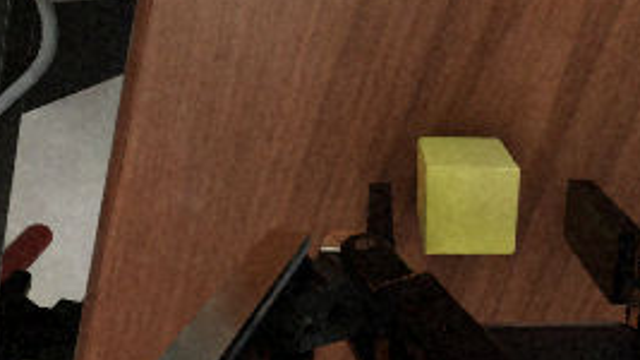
### Give the depth of the yellow cube building block near [473, 212] relative to the camera. In cm, please.
15.4 cm

### Would the yellow cube building block near [473, 212] go between two walls 5.9 cm apart?
yep

